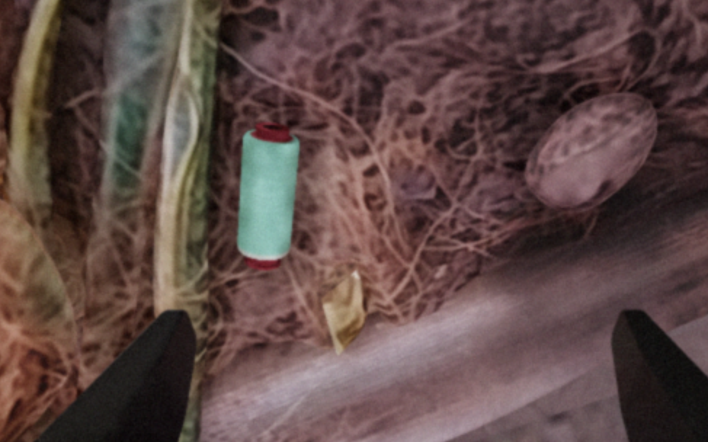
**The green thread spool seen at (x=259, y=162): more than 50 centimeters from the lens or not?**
Nope

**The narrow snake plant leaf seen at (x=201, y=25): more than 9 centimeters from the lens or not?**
Yep

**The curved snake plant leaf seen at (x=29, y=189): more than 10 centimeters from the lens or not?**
Yep

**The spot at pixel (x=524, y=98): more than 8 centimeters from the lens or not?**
Yep

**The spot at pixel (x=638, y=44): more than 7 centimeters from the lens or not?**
Yep

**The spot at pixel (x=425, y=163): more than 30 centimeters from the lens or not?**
Nope

